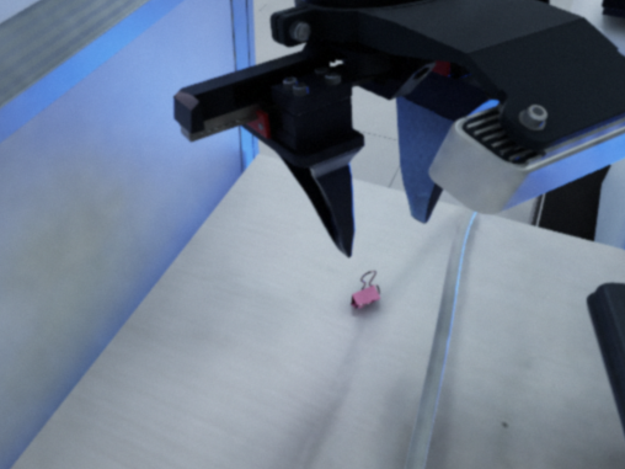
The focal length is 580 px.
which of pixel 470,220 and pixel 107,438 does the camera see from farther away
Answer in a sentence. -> The farther one is pixel 470,220.
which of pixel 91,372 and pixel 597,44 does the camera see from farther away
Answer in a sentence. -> The farther one is pixel 91,372.
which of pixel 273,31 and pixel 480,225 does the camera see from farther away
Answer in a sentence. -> The farther one is pixel 480,225.
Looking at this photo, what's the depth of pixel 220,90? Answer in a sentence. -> It's roughly 20.2 cm from the lens.
